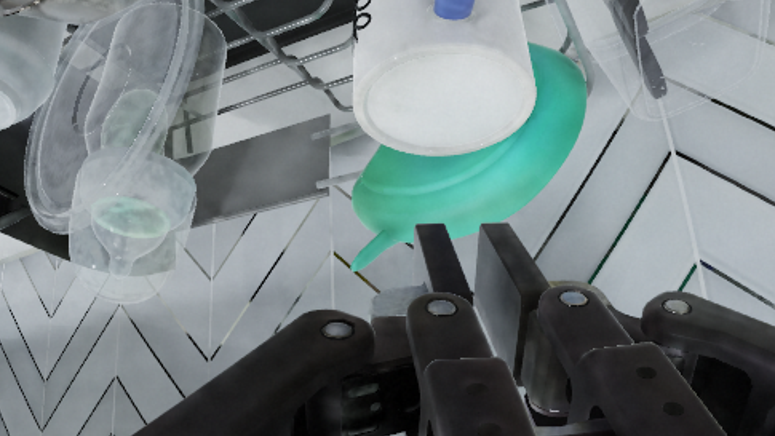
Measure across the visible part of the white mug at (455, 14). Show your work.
True size ≈ 7.7 cm
Opposite edges: (353, 35), (519, 2)
Size in pixels = sqrt((519 - 353)^2 + (35 - 2)^2) = 169 px
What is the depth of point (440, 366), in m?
0.096
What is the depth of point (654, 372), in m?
0.090
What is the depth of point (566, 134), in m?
0.330
